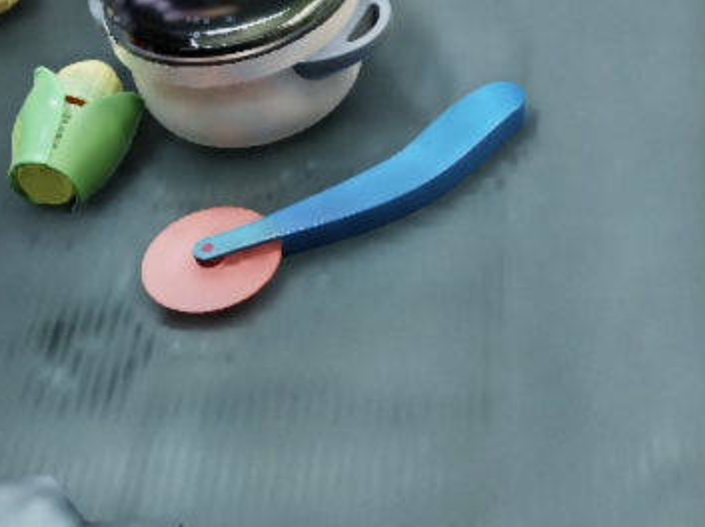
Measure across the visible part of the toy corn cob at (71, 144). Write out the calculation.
True span ≈ 5.0 cm
Opposite edges: (14, 125), (121, 161)
Span in pixels = √((121 − 14)² + (161 − 125)²) = 113 px
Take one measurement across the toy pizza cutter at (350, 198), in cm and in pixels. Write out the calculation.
True span ≈ 17.7 cm
Opposite edges: (145, 288), (525, 123)
Span in pixels = √((525 − 145)² + (288 − 123)²) = 414 px
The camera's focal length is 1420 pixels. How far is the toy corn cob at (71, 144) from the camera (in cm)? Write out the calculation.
Distance from the camera = focal length × true span / span in pixels = 1420 × 5.0 / 113 = 62.8 cm
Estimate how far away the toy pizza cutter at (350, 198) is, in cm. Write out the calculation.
Distance from the camera = focal length × true span / span in pixels = 1420 × 17.7 / 414 = 60.7 cm
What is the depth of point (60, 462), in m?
0.533
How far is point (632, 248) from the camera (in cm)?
55.4
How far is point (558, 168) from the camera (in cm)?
59.3
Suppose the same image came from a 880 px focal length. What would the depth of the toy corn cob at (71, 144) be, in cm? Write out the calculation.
Distance from the camera = focal length × true span / span in pixels = 880 × 5.0 / 113 = 38.9 cm
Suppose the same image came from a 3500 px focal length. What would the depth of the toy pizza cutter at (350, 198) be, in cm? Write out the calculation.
Distance from the camera = focal length × true span / span in pixels = 3500 × 17.7 / 414 = 149.6 cm
